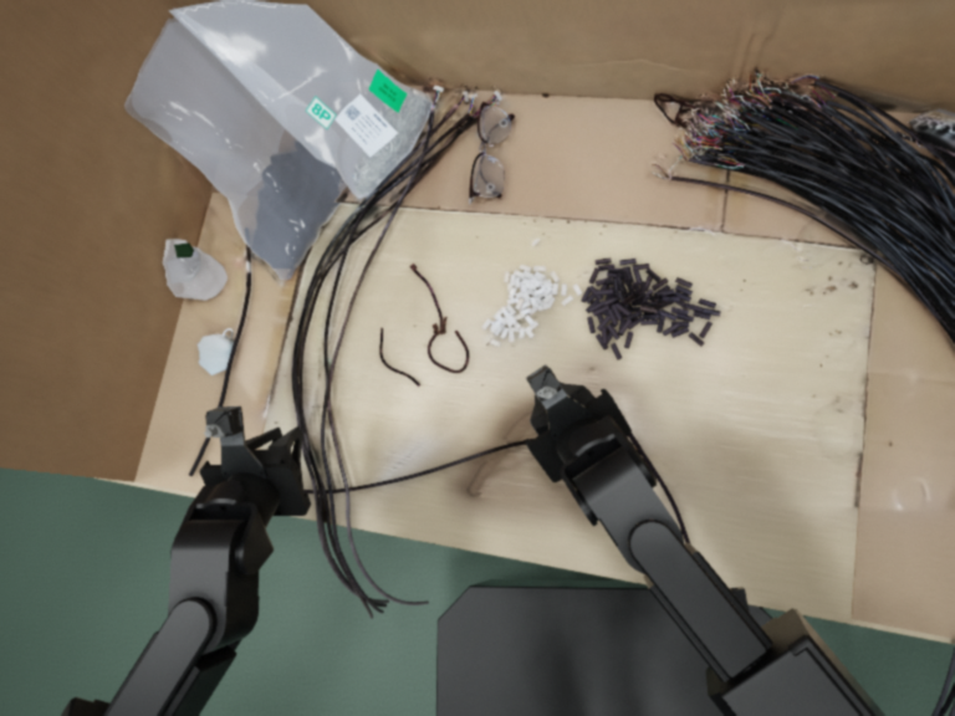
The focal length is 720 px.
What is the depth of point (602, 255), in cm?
91.3
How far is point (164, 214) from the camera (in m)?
0.96
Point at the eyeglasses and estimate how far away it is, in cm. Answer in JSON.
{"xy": [493, 122], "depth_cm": 95.6}
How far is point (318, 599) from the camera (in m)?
1.63
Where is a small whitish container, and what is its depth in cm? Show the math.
Position in the image: (194, 275)
Endpoints: (191, 298), (197, 247)
Size in pixels = √((197 - 191)² + (298 - 247)²) = 51 px
Actual size ≈ 7.1 cm
Distance from the camera = focal length · actual size / size in pixels = 720 · 7.1 / 51 = 100.2 cm
